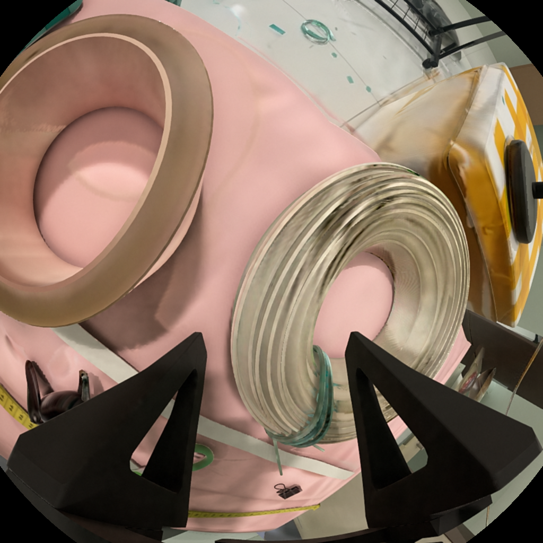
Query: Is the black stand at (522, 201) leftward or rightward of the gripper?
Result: right
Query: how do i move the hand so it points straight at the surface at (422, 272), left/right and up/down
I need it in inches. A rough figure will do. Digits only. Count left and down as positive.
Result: [-3, -1]
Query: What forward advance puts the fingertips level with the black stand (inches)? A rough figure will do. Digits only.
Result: 2
